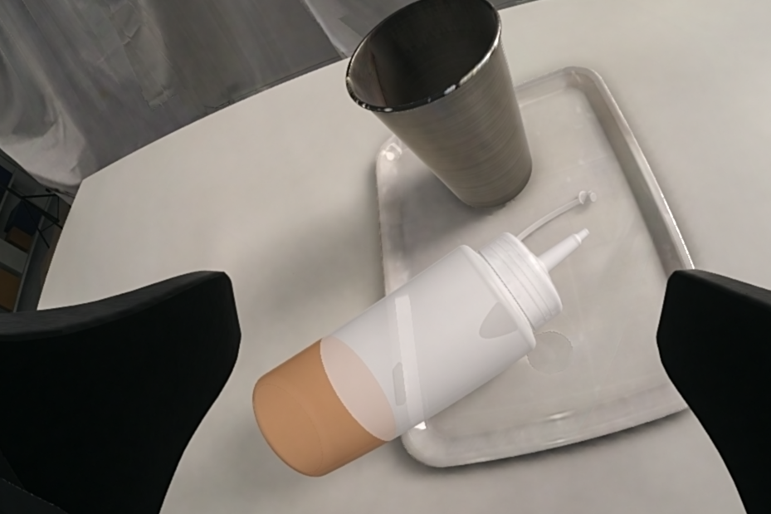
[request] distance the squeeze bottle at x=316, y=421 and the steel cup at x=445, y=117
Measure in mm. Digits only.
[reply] 161
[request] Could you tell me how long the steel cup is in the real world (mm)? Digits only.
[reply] 121
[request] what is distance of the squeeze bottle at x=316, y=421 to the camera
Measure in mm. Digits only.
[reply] 187
